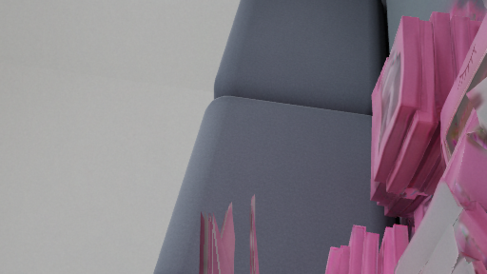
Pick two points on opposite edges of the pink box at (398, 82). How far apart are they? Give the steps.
True size ≈ 18.8 cm
Edges: (395, 159), (402, 15)
Apparent size = √((402 - 395)² + (159 - 15)²) = 144 px
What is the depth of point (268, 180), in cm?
112.3
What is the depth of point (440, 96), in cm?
61.3
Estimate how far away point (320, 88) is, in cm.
135.6
